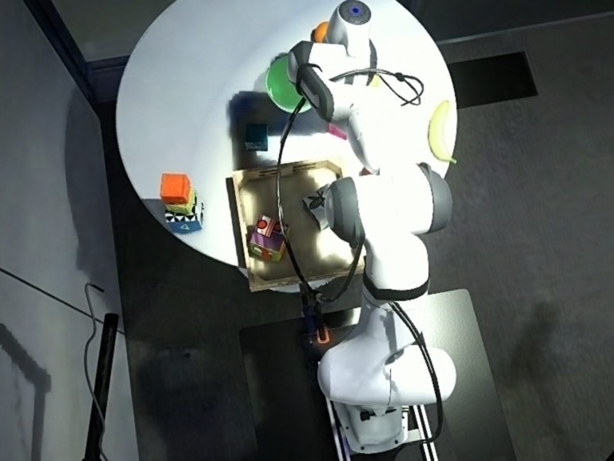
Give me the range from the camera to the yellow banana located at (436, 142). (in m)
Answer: Approx. 1.62 meters.
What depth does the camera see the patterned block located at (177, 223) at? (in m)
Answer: Approx. 1.51 meters.
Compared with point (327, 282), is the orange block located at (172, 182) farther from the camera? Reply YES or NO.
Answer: NO.
